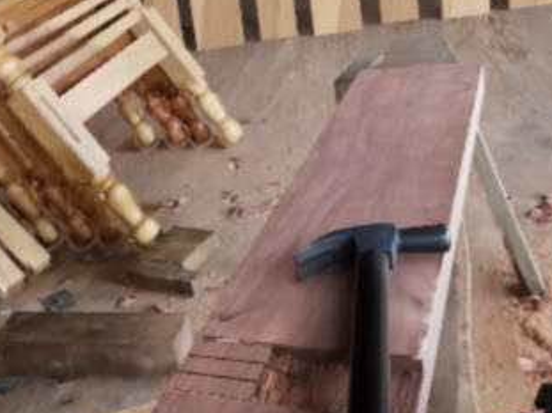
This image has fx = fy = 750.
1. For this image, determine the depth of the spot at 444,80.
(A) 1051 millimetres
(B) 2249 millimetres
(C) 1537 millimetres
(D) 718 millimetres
A
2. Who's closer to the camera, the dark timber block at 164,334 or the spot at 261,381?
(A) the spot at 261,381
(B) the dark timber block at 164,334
A
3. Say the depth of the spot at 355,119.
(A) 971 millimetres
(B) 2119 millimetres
A
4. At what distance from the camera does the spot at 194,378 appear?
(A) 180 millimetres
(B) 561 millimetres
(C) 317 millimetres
B
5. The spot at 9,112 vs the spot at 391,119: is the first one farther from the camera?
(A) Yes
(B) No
A
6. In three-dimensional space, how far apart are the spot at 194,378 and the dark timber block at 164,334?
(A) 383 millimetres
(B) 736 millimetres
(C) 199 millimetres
B
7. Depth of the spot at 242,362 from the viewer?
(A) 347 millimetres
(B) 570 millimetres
B
